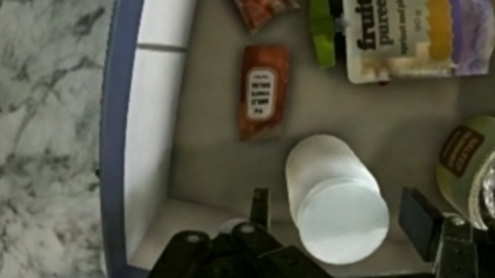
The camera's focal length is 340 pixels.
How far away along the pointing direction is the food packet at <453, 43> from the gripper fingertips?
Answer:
Roughly 5.0cm.
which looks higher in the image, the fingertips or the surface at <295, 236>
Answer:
The fingertips.
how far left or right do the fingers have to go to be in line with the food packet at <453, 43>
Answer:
Right 8.5cm.
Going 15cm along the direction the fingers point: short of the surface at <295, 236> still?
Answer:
No.
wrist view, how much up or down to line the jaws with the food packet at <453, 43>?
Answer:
Up 8.5cm.
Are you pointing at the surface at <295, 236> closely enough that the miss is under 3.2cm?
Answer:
No.
